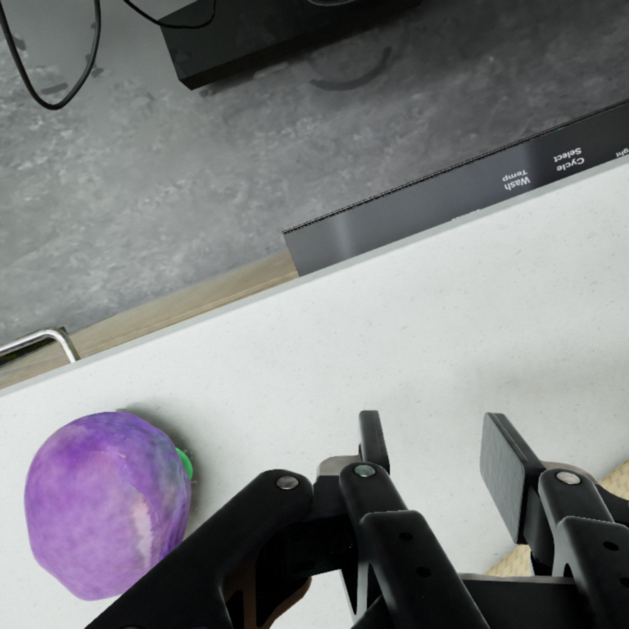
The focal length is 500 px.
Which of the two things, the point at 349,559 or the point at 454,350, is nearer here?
the point at 349,559

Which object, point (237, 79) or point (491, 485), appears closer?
point (491, 485)

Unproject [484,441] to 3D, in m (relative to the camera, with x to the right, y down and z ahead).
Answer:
(0.054, 0.040, 0.159)

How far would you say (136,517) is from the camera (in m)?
0.203

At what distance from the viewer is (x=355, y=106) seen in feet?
3.410

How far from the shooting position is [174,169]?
3.545 ft

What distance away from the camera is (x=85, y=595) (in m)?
0.211

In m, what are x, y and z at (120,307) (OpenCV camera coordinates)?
(-0.447, -0.016, 1.148)

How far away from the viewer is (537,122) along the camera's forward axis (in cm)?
103.1

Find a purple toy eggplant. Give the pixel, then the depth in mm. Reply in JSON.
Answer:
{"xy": [92, 507], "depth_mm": 199}

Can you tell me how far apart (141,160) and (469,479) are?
3.391ft

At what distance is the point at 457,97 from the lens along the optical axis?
102.8 cm

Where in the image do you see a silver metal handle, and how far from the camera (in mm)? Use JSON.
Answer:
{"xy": [5, 347], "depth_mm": 362}

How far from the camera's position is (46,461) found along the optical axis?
0.207m

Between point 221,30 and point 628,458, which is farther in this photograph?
point 221,30

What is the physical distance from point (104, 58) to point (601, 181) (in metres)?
1.106

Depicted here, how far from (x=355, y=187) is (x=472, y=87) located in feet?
1.015

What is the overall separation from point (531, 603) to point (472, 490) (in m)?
0.181

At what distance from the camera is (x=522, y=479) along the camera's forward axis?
0.124m
